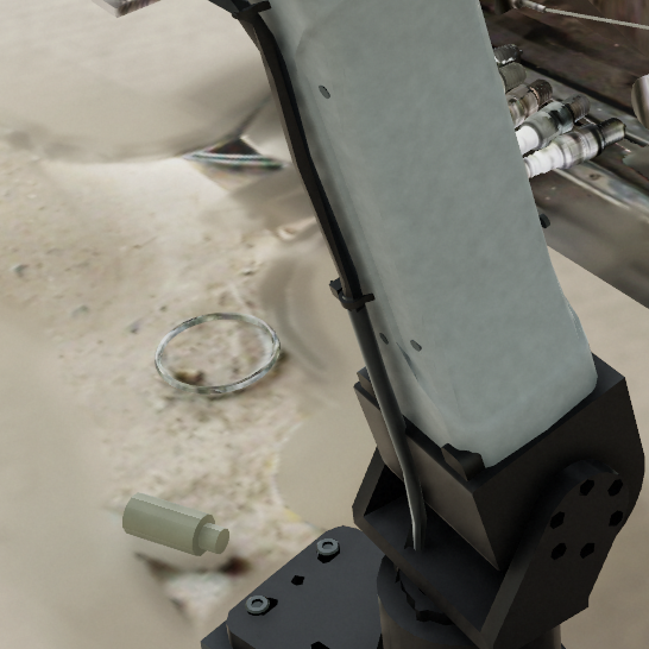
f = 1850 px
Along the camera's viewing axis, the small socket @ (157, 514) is 111.1 cm out.
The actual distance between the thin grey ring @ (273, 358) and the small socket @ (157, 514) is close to 17.7 cm.
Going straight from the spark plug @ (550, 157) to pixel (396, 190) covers 46.2 cm.
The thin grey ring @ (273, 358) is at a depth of 124.9 cm.
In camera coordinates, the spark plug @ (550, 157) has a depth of 94.9 cm.
